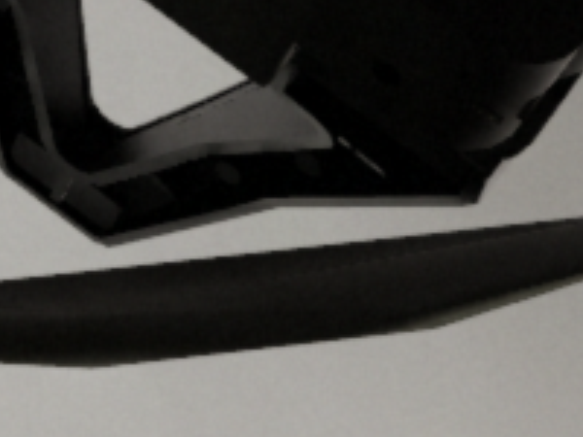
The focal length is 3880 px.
Prompt: Camera distance of point (281, 202)?
Response: 34.3 cm

Prompt: Camera distance of point (502, 286)?
Response: 21.0 cm

Prompt: Camera distance of point (18, 45)?
Response: 36.1 cm

Prompt: Camera distance of point (158, 199)?
Response: 36.6 cm

Prompt: Camera distance of point (246, 222)?
Response: 67.5 cm

Prompt: Camera distance of point (132, 412)?
Response: 66.0 cm

Prompt: Estimate the distance between the camera and point (59, 117).
Response: 36.2 cm

